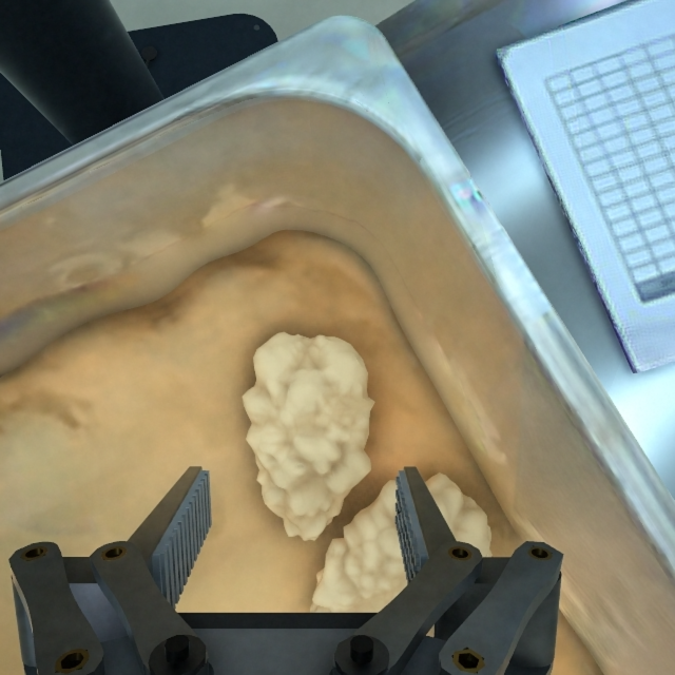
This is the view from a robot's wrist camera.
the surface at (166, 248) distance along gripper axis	4.1cm
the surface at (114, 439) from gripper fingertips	11.3cm
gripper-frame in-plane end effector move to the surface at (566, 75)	15.0cm right, then 18.9cm up
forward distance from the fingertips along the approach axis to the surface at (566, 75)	15.6cm
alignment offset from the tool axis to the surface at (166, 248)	6.0cm left, then 9.0cm up
